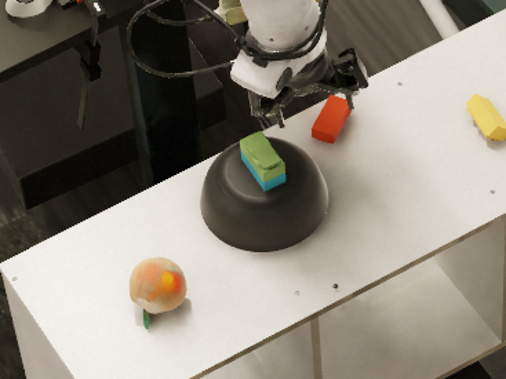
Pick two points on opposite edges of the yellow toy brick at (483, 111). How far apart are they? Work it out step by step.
Real size ≈ 7.2 cm
Opposite edges: (472, 96), (503, 139)
Size in the image = √((503 - 472)² + (139 - 96)²) = 53 px
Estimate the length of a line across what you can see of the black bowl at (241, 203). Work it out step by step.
Real size ≈ 16.7 cm
Opposite edges: (201, 194), (328, 194)
Size in the image = 328 - 201 = 127 px
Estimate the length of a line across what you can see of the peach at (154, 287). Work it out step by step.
Real size ≈ 7.2 cm
Opposite edges: (136, 303), (179, 266)
Size in the image = √((179 - 136)² + (303 - 266)²) = 57 px
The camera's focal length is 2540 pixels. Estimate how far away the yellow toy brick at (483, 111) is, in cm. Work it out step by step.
Depth = focal length · real size / size in the image = 2540 · 7.2 / 53 = 345.1 cm
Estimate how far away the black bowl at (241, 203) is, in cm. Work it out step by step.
Depth = focal length · real size / size in the image = 2540 · 16.7 / 127 = 334.0 cm
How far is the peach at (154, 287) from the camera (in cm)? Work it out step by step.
Depth = focal length · real size / size in the image = 2540 · 7.2 / 57 = 320.8 cm
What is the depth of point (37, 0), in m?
3.560
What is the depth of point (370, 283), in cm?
327.5
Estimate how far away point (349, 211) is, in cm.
334.8
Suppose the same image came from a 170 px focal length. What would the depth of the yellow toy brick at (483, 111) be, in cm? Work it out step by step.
Depth = focal length · real size / size in the image = 170 · 7.2 / 53 = 23.1 cm
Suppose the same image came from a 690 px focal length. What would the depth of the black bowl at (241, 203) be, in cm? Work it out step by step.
Depth = focal length · real size / size in the image = 690 · 16.7 / 127 = 90.7 cm
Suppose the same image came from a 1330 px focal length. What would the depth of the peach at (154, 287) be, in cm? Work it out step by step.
Depth = focal length · real size / size in the image = 1330 · 7.2 / 57 = 168.0 cm
